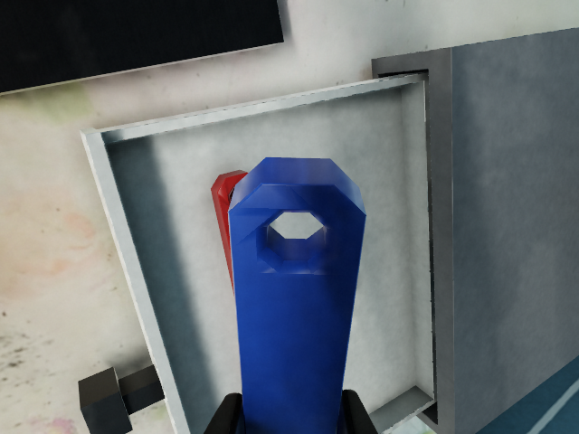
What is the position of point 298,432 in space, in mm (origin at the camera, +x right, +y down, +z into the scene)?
(2, 47, 88)

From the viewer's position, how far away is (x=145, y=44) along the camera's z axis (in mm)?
145

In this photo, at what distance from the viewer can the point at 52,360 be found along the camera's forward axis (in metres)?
0.173

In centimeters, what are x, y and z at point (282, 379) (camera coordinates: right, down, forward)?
(-0.1, 3.1, 7.8)

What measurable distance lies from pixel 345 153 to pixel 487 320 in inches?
5.03

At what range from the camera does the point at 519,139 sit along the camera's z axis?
0.209m

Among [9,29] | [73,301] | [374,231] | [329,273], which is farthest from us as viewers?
[374,231]

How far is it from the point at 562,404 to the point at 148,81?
0.484 m

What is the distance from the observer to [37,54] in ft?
0.430

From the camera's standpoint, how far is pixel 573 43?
21.2 centimetres

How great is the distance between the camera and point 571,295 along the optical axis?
27.7 centimetres

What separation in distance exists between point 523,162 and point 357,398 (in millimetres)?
180

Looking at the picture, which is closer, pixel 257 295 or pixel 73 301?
pixel 257 295

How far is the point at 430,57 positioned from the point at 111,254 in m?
0.165

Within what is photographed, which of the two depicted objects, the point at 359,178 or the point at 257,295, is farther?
the point at 359,178

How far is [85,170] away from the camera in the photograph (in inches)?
6.38

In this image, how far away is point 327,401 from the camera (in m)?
0.082
